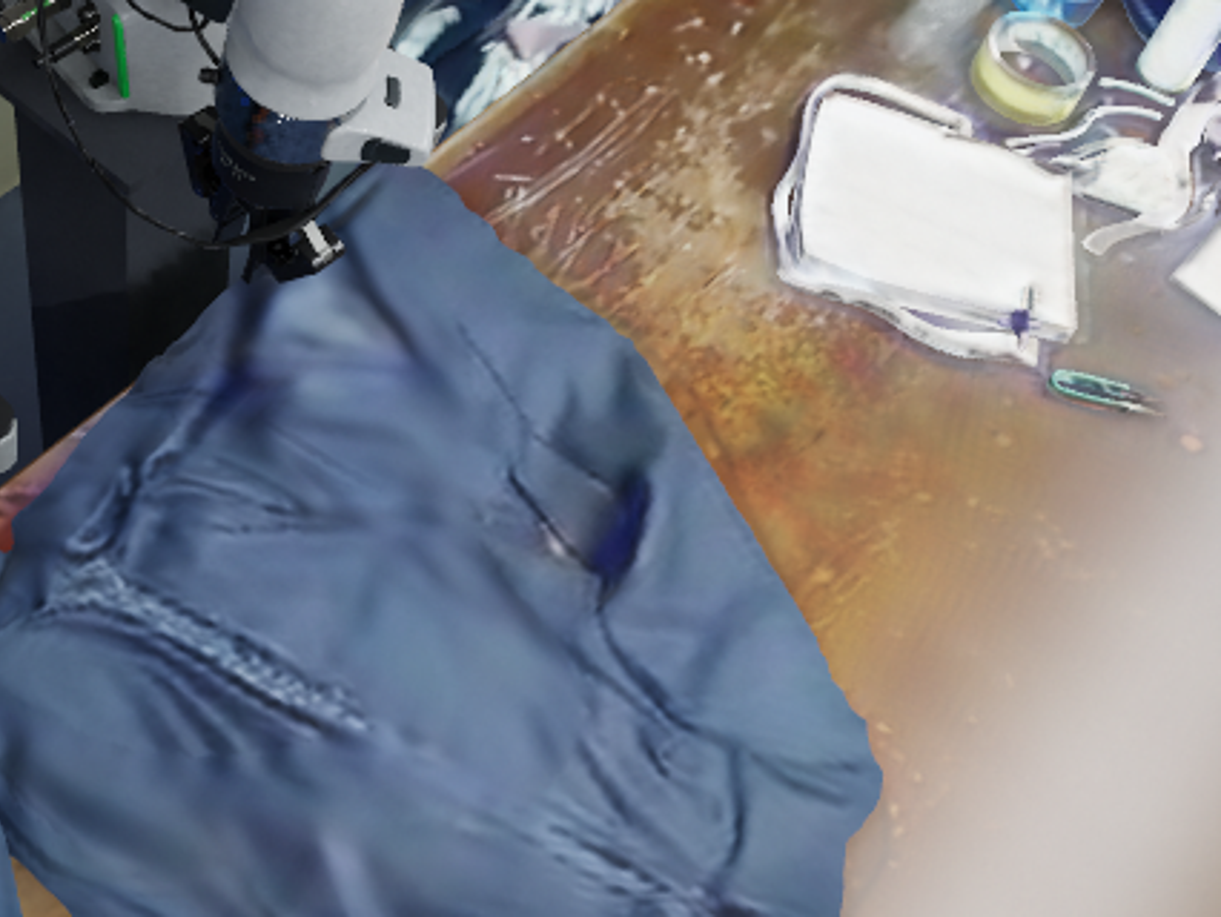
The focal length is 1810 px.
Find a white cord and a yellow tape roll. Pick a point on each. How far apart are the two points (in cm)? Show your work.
White cord: at (798, 282), depth ~ 139.5 cm
Yellow tape roll: at (1081, 67), depth ~ 155.4 cm
Difference across the image ~ 33.8 cm
Depth difference = 155.4 - 139.5 = 15.9 cm
Total distance = sqrt(difference across the image**2 + depth difference**2) = sqrt(33.8**2 + 15.9**2) = 37.4 cm
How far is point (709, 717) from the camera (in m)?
1.18
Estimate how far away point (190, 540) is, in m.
1.19
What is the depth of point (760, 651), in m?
1.21
